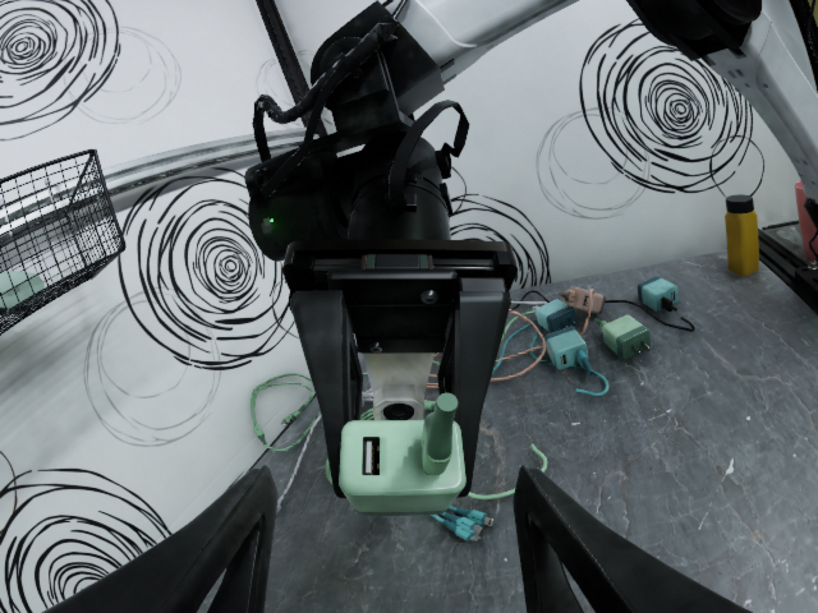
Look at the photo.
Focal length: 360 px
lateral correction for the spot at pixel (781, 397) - right
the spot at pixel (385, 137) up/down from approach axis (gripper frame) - up: 10 cm
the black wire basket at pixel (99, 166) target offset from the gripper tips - left: 23 cm, up: 11 cm, forward: 16 cm
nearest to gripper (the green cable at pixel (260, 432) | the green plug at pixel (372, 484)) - the green plug
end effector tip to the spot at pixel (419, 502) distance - 2 cm
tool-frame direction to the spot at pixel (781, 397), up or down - down
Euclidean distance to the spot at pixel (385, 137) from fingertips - 20 cm
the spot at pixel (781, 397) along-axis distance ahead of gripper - 6 cm
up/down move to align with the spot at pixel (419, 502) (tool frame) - down: 2 cm
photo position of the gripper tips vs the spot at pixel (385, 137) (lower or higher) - lower
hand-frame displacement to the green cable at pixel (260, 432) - left: 20 cm, down: 26 cm, forward: 29 cm
